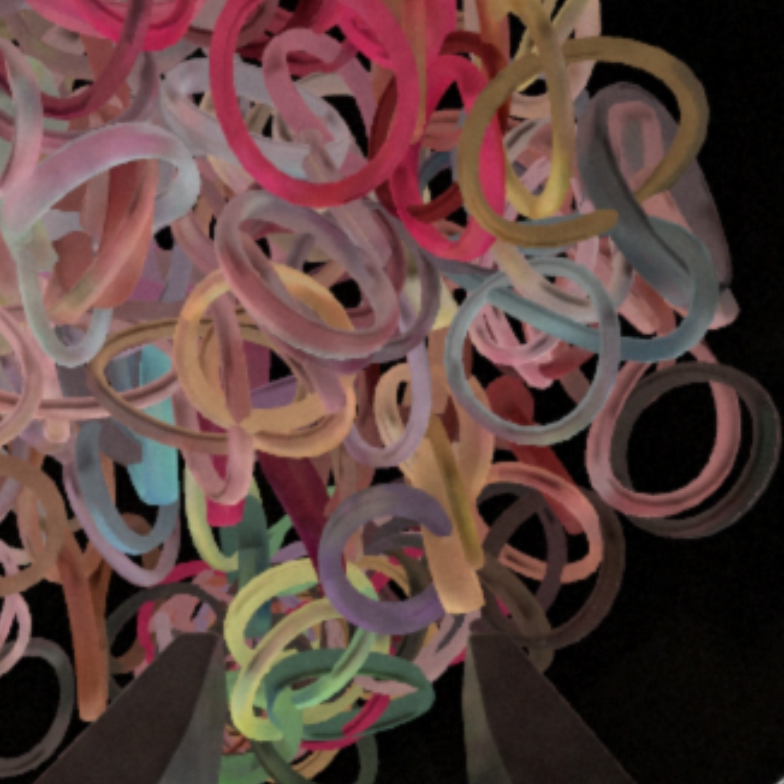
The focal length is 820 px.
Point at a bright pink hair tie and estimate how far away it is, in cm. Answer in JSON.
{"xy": [220, 68], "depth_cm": 7.5}
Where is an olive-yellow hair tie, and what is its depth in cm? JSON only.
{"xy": [513, 73], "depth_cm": 7.6}
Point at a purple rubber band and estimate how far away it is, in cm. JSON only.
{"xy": [402, 494], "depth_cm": 9.6}
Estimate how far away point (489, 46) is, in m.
0.085
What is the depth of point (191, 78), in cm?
9.4
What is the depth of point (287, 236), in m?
0.101
